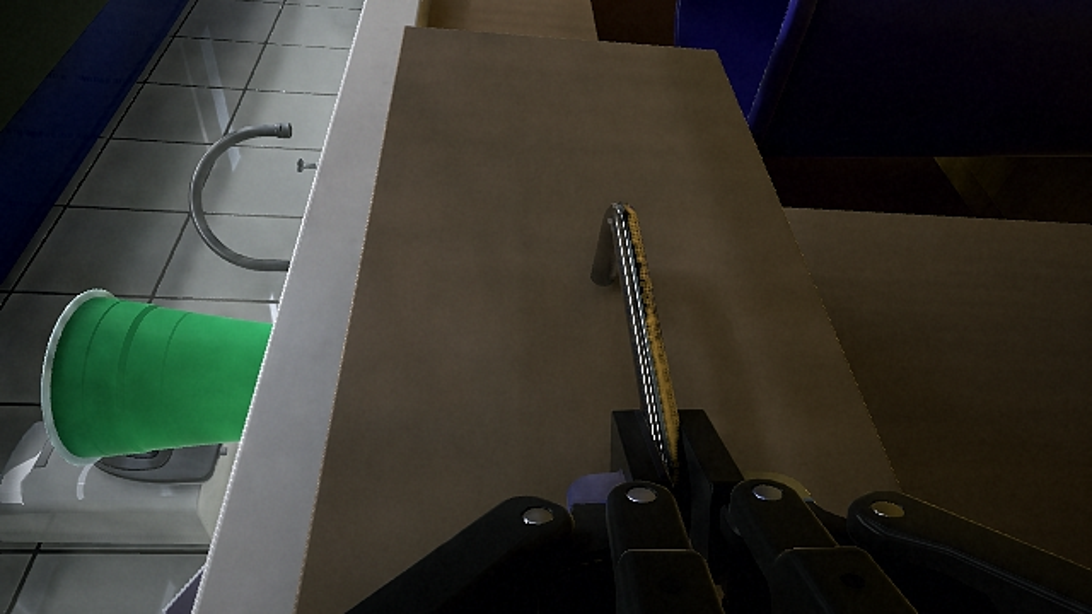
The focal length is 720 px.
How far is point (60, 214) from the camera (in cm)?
120.6
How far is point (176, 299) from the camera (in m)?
1.107
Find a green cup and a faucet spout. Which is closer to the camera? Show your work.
Green cup: at (139, 391), depth ≈ 34.9 cm
Faucet spout: at (198, 219), depth ≈ 105.4 cm
Comparison: 34.9 < 105.4
Answer: green cup
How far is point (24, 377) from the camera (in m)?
0.982
